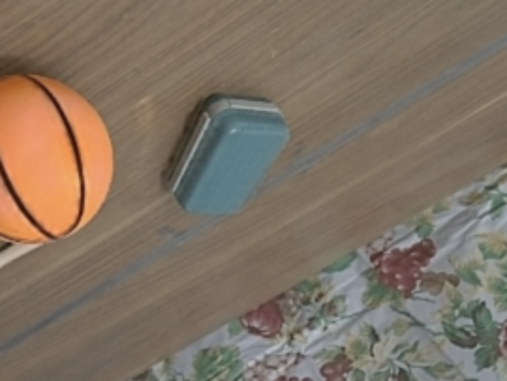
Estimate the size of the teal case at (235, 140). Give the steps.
Actual size ≈ 11.8 cm
Opposite edges: (199, 213), (257, 97)
Size in the image = √((257 - 199)² + (213 - 97)²) = 130 px
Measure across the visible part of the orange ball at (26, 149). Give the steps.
Actual size ≈ 11.0 cm
Opposite edges: (26, 75), (26, 243)
Size in the image = 243 - 75 = 168 px
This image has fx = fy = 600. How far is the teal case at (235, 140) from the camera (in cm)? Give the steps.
Distance = focal length · actual size / size in the image = 600 · 11.8 / 130 = 54.5 cm
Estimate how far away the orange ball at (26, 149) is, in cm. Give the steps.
Distance = focal length · actual size / size in the image = 600 · 11.0 / 168 = 39.3 cm
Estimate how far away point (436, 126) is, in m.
0.713
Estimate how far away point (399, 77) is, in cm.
61.1
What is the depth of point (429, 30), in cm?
57.3
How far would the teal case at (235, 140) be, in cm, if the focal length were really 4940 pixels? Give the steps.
Distance = focal length · actual size / size in the image = 4940 · 11.8 / 130 = 448.4 cm
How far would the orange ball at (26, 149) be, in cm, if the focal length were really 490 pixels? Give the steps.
Distance = focal length · actual size / size in the image = 490 · 11.0 / 168 = 32.1 cm
